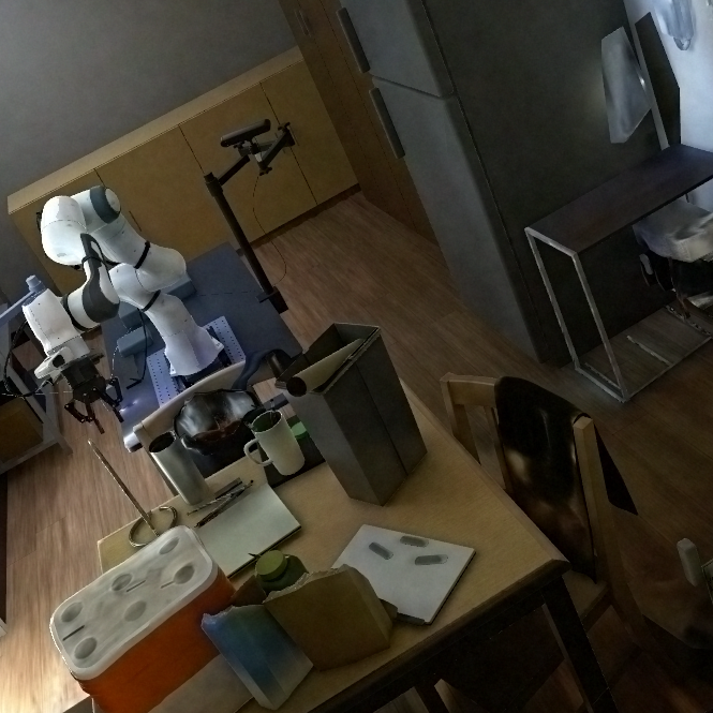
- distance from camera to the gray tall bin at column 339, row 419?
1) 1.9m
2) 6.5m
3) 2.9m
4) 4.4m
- 1)
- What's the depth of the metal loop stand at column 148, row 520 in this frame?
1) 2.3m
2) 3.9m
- 1)
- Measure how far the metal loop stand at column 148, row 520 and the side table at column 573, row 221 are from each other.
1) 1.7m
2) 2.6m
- 1)
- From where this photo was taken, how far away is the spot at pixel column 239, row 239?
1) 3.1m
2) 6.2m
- 1)
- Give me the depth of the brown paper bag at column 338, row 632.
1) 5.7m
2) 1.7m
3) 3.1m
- 2)
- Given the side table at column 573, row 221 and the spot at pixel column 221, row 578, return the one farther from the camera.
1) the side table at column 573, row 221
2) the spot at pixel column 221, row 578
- 1)
